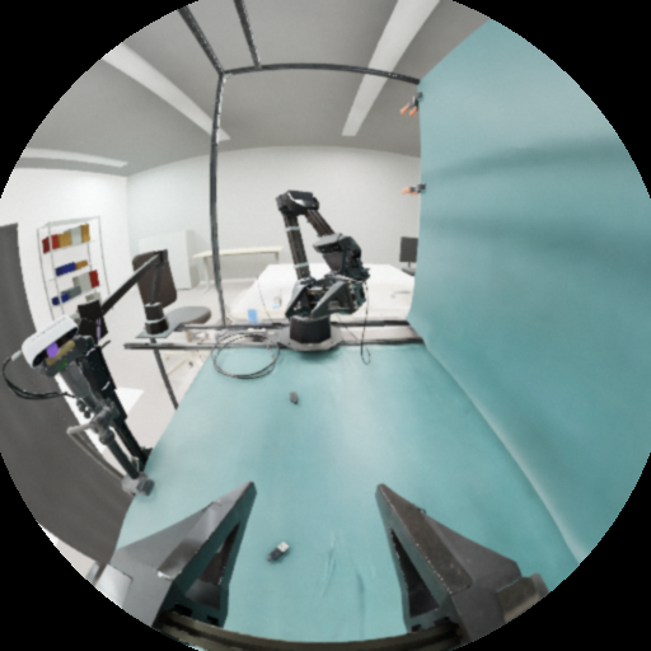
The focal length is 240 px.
1. what depth is point (182,467) at
(Unit: cm) Round it. Digits only.
33
2. Estimate how far from the lens point (424,280) is. (Unit: cm) Round it. Digits only.
80
3. farther from camera: point (116,399) or point (350,453)?
point (350,453)
4. Compared with point (421,375), is point (523,390) closer to the camera? Return a boolean.
True
5. Let me check the distance from point (523,390) to point (350,453). (Unit: cm) Round it. Digits only.
37
6. Compute the depth of point (446,336) in camera coordinates. (Unit: cm) Round it. Digits only.
66
7. How far is point (421,375) away from point (182,467)? (Unit: cm) Round it. Digits only.
60
8. how far is it point (116,399) to point (424,280)
(Unit: cm) Round it. Digits only.
91
